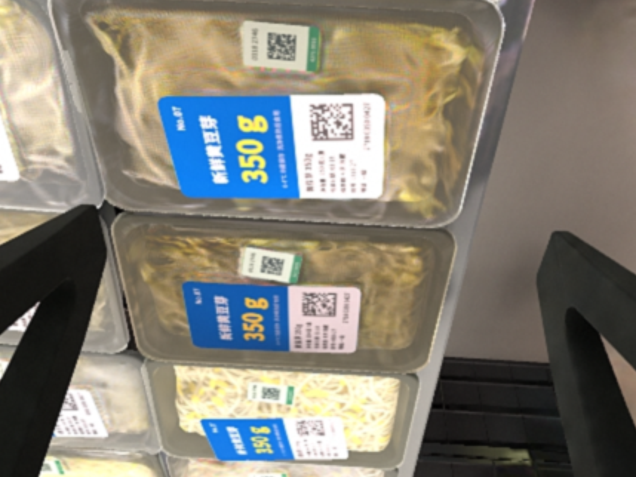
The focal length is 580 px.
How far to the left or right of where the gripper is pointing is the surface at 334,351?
right: 0.003 m
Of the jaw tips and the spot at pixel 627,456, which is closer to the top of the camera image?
the jaw tips
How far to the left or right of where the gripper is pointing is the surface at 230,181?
left: 0.049 m
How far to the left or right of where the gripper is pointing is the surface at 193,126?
left: 0.063 m
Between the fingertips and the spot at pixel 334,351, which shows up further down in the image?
the spot at pixel 334,351
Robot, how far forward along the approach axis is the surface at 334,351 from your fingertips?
0.136 m
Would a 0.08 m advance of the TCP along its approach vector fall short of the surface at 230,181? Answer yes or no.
yes
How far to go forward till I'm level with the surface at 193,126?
0.134 m
